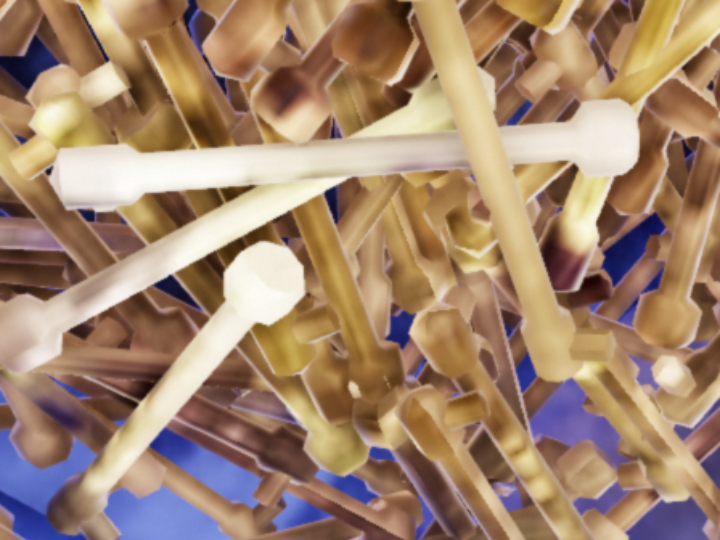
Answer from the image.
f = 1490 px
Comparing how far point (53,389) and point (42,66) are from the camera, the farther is point (42,66).
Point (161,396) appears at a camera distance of 0.241 meters.
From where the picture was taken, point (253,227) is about 0.221 meters away.
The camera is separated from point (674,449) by 0.263 meters.
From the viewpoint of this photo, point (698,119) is 0.241 meters away.
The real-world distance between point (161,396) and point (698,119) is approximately 0.098 meters.
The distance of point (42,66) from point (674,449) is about 0.140 meters.
